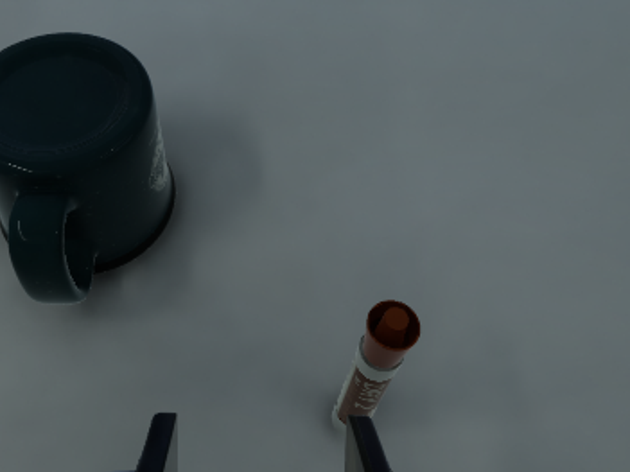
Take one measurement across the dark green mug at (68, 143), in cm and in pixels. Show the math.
True span ≈ 13.1 cm
Endpoints: (26, 39), (120, 267)
Span in pixels = √((120 − 26)² + (267 − 39)²) = 247 px
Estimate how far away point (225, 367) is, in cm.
33.9
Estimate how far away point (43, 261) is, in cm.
29.3
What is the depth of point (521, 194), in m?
0.405
